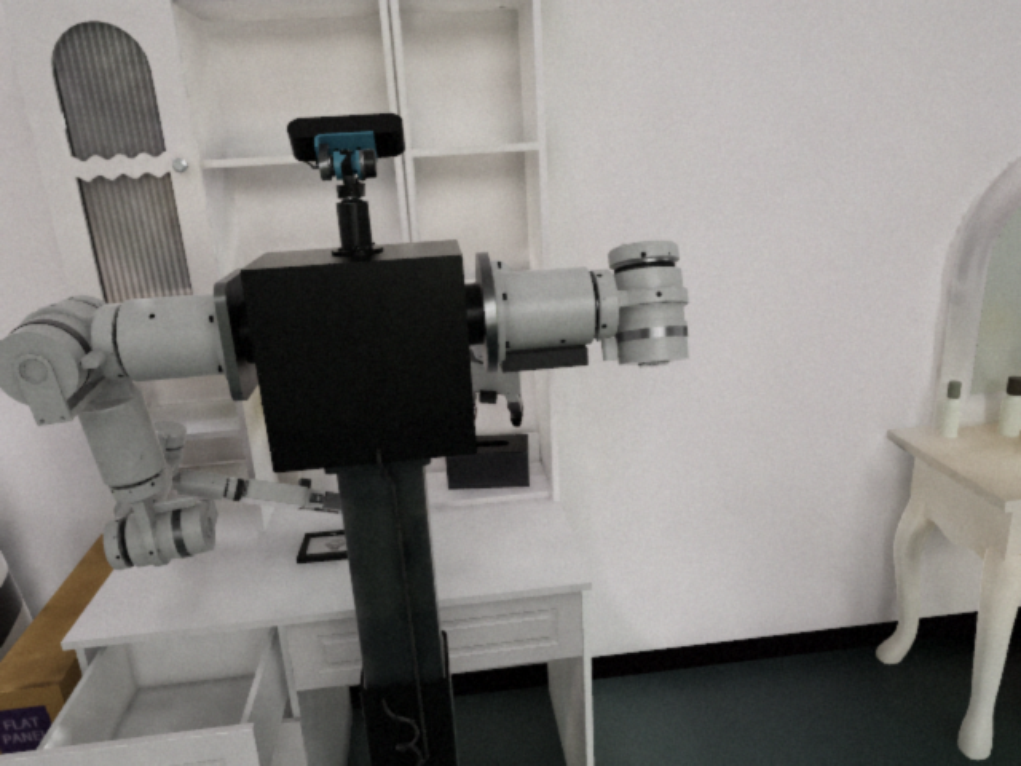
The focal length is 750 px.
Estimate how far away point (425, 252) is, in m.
1.01
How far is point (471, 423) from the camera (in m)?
1.05
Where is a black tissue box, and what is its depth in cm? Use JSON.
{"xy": [492, 455], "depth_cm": 187.5}
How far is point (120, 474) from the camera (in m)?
1.14
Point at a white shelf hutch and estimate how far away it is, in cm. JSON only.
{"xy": [227, 222], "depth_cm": 170.1}
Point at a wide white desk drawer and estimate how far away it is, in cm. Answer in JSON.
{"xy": [552, 634], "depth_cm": 154.4}
